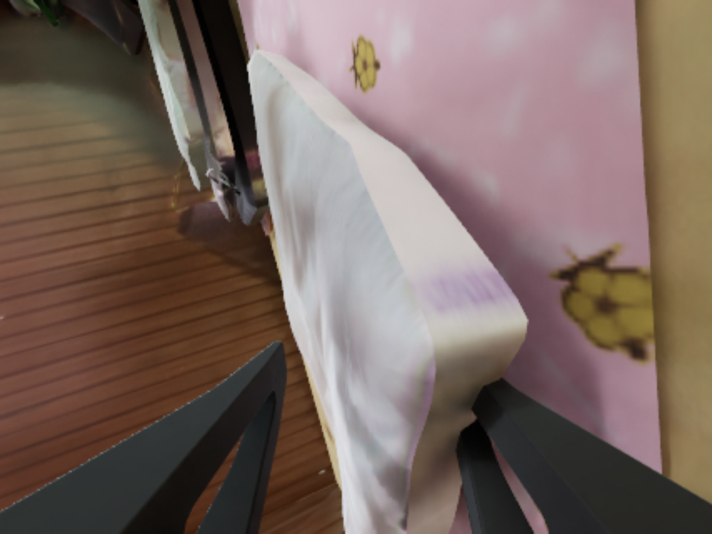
Please estimate how far the folded cloth near (x=175, y=92) lies from the spot at (x=167, y=516). Use a full sentence.
=> The distance from the folded cloth near (x=175, y=92) to the spot at (x=167, y=516) is 35.7 centimetres.
Please estimate how far the spot at (x=697, y=362) lies from the spot at (x=179, y=95). Use a full sentence.
=> The distance from the spot at (x=697, y=362) to the spot at (x=179, y=95) is 37.9 centimetres.
Please estimate how far the spot at (x=87, y=207) lies from the spot at (x=137, y=369). Use a full sentence.
=> The distance from the spot at (x=87, y=207) to the spot at (x=137, y=369) is 24.4 centimetres.
Please estimate how far the spot at (x=571, y=59) lies from the spot at (x=487, y=30). Use a full sentence.
=> The distance from the spot at (x=571, y=59) to the spot at (x=487, y=30) is 2.6 centimetres.
What depth does the camera see the spot at (x=487, y=30) at? Use a full sentence.
=> The picture puts the spot at (x=487, y=30) at a depth of 8.9 centimetres.
